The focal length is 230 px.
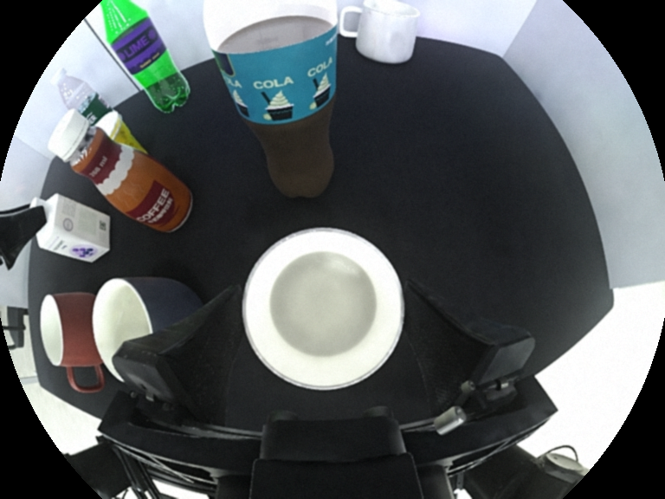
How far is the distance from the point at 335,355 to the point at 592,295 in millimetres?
417

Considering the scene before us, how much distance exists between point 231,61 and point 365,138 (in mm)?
196

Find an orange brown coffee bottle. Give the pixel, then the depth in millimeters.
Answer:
(151, 183), 151 millimeters

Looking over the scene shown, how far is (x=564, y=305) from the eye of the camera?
19.9cm

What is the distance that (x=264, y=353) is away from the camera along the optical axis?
0.111 metres

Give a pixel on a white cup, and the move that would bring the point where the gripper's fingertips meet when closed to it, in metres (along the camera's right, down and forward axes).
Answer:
(383, 41), offset (0.077, -0.323, 0.116)

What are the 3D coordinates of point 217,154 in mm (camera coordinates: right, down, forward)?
(-136, -112, 238)

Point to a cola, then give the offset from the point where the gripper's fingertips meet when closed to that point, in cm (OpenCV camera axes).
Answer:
(260,47), offset (-2.3, -10.2, -5.7)

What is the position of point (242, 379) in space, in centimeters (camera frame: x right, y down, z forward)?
(-8.7, 12.4, 18.9)

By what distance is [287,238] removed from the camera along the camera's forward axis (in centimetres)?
11.5

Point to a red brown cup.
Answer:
[78,320]

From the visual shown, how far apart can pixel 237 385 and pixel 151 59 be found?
0.395 metres

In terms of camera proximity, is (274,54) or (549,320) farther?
(549,320)

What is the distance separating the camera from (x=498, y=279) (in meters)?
0.208

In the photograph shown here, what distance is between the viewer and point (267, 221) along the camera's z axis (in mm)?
221

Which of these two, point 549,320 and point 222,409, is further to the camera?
point 549,320

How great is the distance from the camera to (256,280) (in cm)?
12.4

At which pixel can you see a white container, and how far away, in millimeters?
(70, 234), 145 millimeters

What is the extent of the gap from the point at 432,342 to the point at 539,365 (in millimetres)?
264

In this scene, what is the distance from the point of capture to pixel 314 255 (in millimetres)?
194

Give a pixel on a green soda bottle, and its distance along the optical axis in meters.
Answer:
(171, 92), 0.223 meters

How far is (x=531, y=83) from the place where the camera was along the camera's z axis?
282 mm
